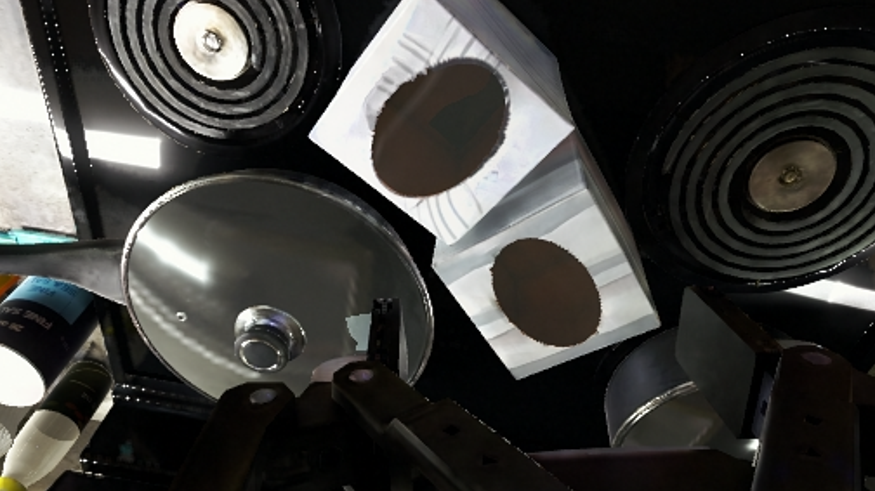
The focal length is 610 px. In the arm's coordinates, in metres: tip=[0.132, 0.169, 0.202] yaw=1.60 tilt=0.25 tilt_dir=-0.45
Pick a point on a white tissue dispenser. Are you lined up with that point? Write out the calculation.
White tissue dispenser: at (443, 58)
Where the gripper would land: (515, 77)
Offset right in the image ≈ -0.039 m
Offset up in the image ≈ 0.011 m
Image right, in the arm's axes = (cos(yaw), sin(yaw)) = (cos(1.60), sin(1.60)) = (-0.029, 1.000)
Image up, in the arm's axes = (-sin(yaw), cos(yaw)) = (-1.000, -0.029)
Move = offset right × image right + offset up × image up = -0.039 × (-0.029, 1.000) + 0.011 × (-1.000, -0.029) = (-0.010, -0.039) m
Goal = tip + move = (0.132, 0.169) + (-0.010, -0.039) = (0.122, 0.130) m
Distance to move = √((-0.010)² + (-0.039)²) = 0.040 m
Lined up (within 0.02 m)? 0.040 ≥ 0.02, so no
